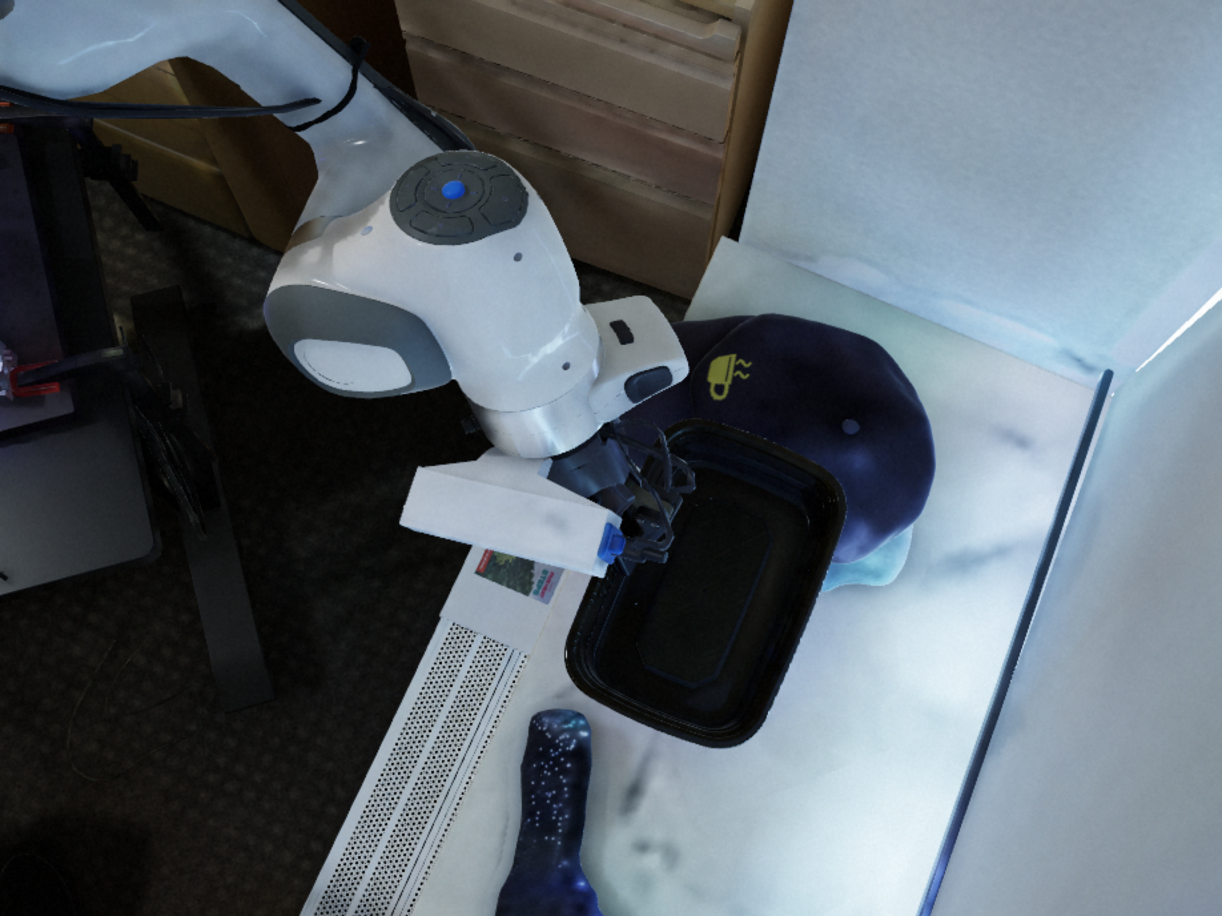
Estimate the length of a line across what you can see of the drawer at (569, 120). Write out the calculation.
Physical size ≈ 39.2 cm
Edge pixels: (411, 72), (724, 168)
Size in the image = √((724 - 411)² + (168 - 72)²) = 327 px
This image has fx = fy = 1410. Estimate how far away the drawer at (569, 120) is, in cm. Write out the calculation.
Distance from the camera = focal length × physical size / size in the image = 1410 × 39.2 / 327 = 169.0 cm
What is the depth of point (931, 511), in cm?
119.8
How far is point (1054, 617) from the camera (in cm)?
107.5
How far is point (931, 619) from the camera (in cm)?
117.3
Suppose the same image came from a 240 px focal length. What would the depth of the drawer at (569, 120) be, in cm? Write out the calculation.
Distance from the camera = focal length × physical size / size in the image = 240 × 39.2 / 327 = 28.8 cm
